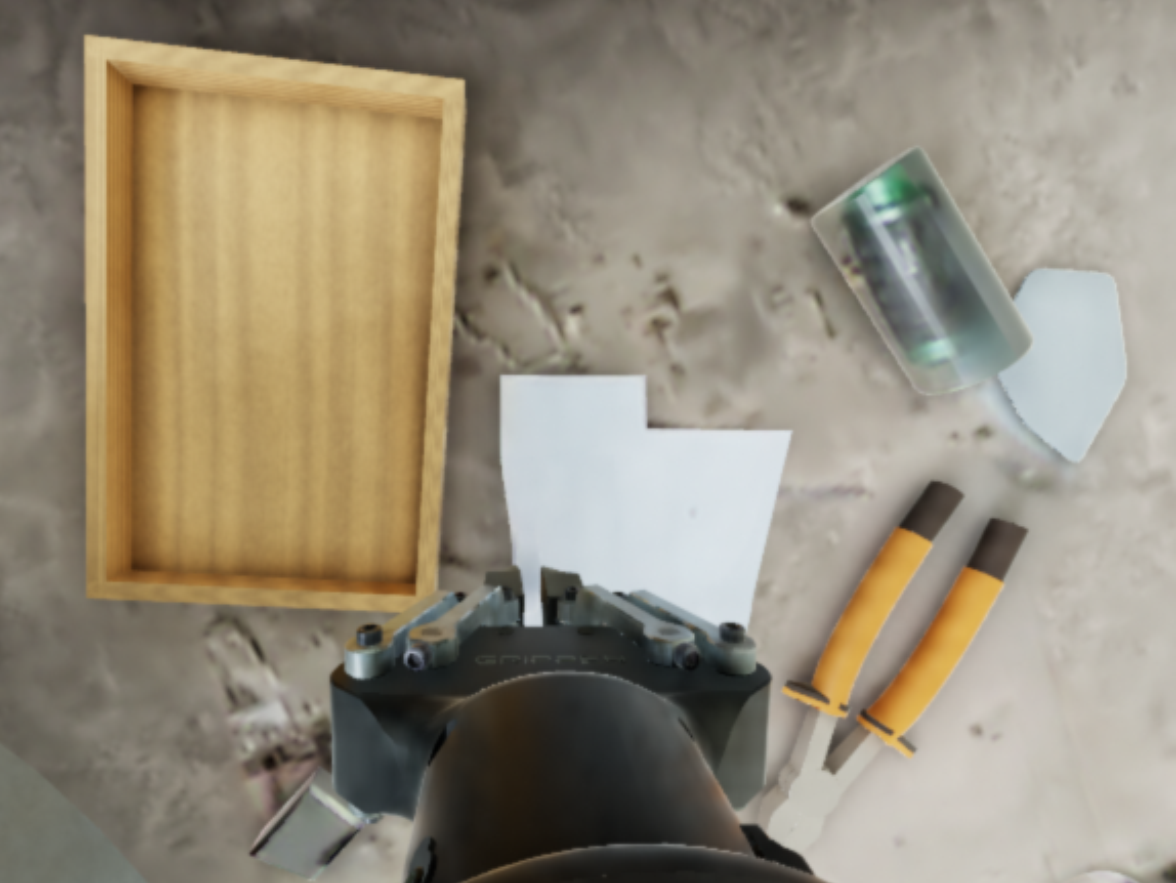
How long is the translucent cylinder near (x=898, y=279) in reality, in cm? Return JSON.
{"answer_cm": 10.3}

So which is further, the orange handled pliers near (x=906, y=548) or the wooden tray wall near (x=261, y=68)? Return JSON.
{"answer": "orange handled pliers"}

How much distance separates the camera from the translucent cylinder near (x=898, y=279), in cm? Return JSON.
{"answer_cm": 24.5}

